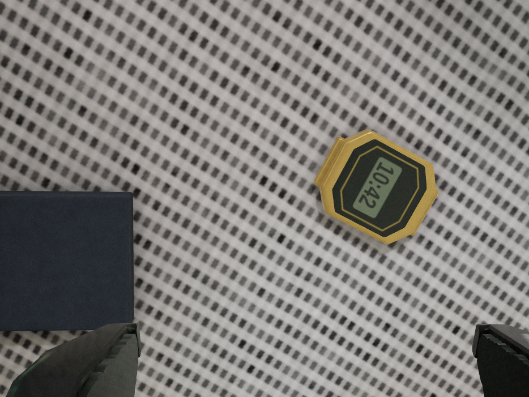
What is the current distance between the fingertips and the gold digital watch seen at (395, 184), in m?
0.134 m
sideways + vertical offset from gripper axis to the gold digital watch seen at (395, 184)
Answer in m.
0.034 m right, 0.027 m down
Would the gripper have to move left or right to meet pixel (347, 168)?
right
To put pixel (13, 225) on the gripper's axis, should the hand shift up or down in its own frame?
down
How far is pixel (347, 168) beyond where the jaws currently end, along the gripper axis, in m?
0.127 m
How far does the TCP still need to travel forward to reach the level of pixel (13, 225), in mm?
113 mm
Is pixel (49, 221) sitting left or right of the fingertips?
left
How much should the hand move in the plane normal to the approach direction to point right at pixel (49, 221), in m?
0.078 m left, 0.033 m down
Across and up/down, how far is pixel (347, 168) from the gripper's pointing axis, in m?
0.018 m right, 0.021 m down
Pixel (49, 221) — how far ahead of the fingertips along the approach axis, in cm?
11.4 cm
